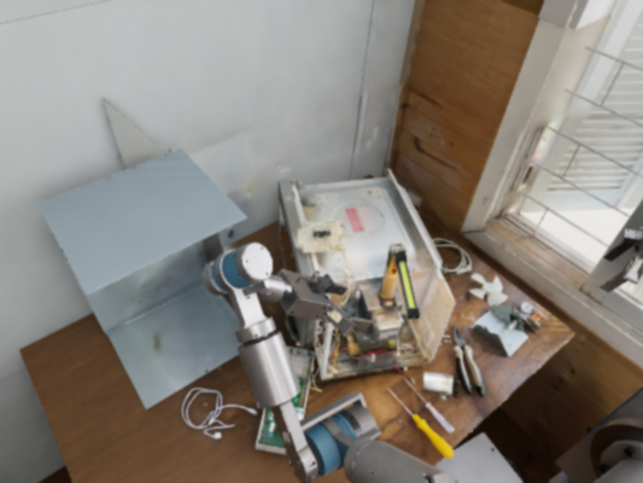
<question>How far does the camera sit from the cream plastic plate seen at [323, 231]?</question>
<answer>44.4 inches.</answer>
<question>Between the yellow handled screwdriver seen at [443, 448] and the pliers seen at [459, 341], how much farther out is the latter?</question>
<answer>8.6 inches.</answer>
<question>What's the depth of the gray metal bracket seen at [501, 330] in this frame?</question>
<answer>54.5 inches.</answer>
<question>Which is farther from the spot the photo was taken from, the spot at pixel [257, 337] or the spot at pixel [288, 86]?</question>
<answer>The spot at pixel [288, 86].</answer>
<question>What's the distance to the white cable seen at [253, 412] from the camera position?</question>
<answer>45.9 inches.</answer>
